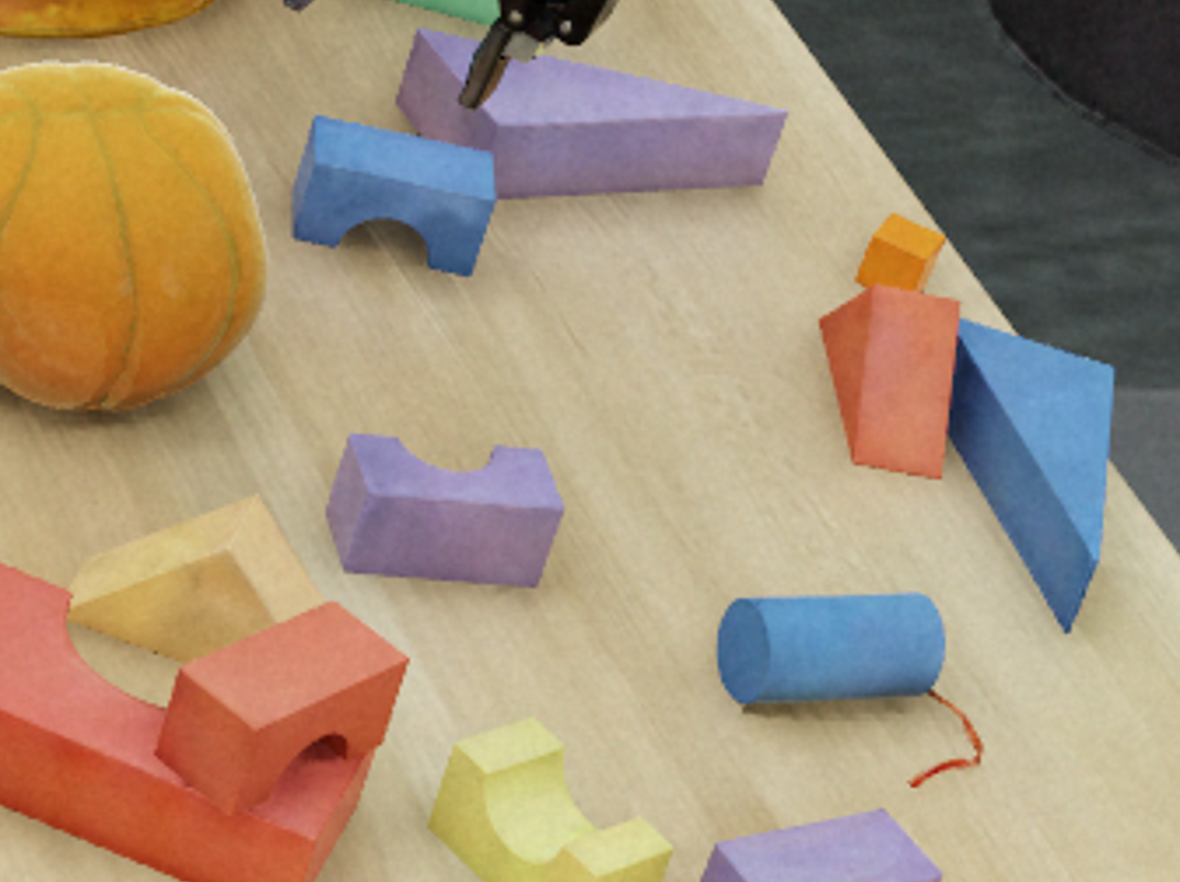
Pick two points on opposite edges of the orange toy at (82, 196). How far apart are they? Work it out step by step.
Physical span: about 12.9 cm
Edges: (82, 63), (82, 409)
Span in pixels = 409 - 63 = 346 px
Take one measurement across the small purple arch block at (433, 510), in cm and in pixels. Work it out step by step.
Physical span: about 8.5 cm
Edges: (329, 501), (559, 521)
Span in pixels = sqrt((559 - 329)^2 + (521 - 501)^2) = 231 px
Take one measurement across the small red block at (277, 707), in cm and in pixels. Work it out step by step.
Physical span: about 8.6 cm
Edges: (164, 762), (398, 649)
Span in pixels = sqrt((398 - 164)^2 + (762 - 649)^2) = 260 px
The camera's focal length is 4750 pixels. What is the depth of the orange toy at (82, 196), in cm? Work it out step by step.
Distance from the camera = focal length * physical span / span in pixels = 4750 * 12.9 / 346 = 177.1 cm
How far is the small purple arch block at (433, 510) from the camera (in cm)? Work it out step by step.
Distance from the camera = focal length * physical span / span in pixels = 4750 * 8.5 / 231 = 174.8 cm
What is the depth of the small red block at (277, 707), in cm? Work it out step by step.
Distance from the camera = focal length * physical span / span in pixels = 4750 * 8.6 / 260 = 157.1 cm
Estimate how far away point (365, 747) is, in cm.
158.1
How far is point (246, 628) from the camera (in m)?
1.645
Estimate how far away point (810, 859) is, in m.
1.607
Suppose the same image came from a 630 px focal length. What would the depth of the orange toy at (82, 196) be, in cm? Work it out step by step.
Distance from the camera = focal length * physical span / span in pixels = 630 * 12.9 / 346 = 23.5 cm
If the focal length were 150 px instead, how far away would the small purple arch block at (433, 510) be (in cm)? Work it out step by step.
Distance from the camera = focal length * physical span / span in pixels = 150 * 8.5 / 231 = 5.5 cm
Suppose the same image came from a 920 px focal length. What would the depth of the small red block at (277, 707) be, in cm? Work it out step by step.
Distance from the camera = focal length * physical span / span in pixels = 920 * 8.6 / 260 = 30.4 cm
